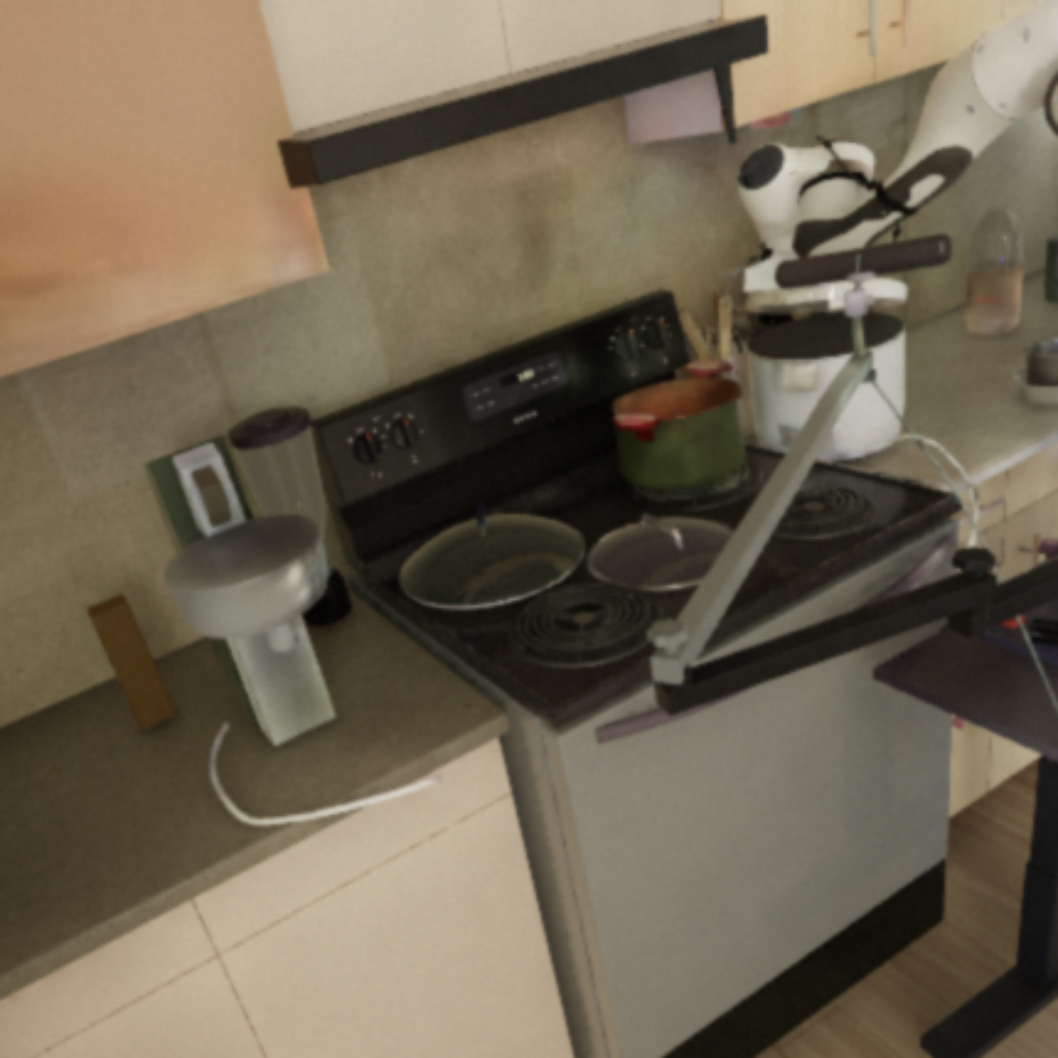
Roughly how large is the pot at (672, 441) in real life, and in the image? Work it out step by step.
Actual size ≈ 20.7 cm
Opposite edges: (618, 438), (740, 415)
Apparent size = sqrt((740 - 618)^2 + (438 - 415)^2) = 124 px
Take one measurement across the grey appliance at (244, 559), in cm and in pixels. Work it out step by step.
Actual size ≈ 43.3 cm
Opposite edges: (187, 445), (325, 720)
Apparent size = sqrt((325 - 187)^2 + (720 - 445)^2) = 308 px
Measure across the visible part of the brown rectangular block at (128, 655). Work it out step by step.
Actual size ≈ 20.9 cm
Opposite edges: (104, 600), (159, 723)
Apparent size = sqrt((159 - 104)^2 + (723 - 600)^2) = 135 px
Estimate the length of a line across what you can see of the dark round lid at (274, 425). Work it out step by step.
Actual size ≈ 13.4 cm
Opposite edges: (229, 441), (309, 414)
Apparent size = sqrt((309 - 229)^2 + (441 - 414)^2) = 84 px
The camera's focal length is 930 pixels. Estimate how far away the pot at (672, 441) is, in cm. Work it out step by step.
Distance from the camera = focal length * actual size / apparent size = 930 * 20.7 / 124 = 155.2 cm
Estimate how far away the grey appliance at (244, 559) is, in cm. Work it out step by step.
Distance from the camera = focal length * actual size / apparent size = 930 * 43.3 / 308 = 130.7 cm
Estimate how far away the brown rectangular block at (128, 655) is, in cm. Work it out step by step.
Distance from the camera = focal length * actual size / apparent size = 930 * 20.9 / 135 = 144.0 cm
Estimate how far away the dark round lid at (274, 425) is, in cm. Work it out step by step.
Distance from the camera = focal length * actual size / apparent size = 930 * 13.4 / 84 = 148.4 cm
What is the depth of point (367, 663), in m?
1.47
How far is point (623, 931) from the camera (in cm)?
137.4
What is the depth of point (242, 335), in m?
1.55
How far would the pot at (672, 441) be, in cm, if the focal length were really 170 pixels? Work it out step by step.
Distance from the camera = focal length * actual size / apparent size = 170 * 20.7 / 124 = 28.4 cm
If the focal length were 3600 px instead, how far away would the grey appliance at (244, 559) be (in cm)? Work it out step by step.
Distance from the camera = focal length * actual size / apparent size = 3600 * 43.3 / 308 = 506.1 cm
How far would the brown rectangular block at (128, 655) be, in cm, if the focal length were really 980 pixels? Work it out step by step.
Distance from the camera = focal length * actual size / apparent size = 980 * 20.9 / 135 = 151.7 cm
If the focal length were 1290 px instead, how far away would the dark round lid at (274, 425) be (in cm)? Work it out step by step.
Distance from the camera = focal length * actual size / apparent size = 1290 * 13.4 / 84 = 205.8 cm
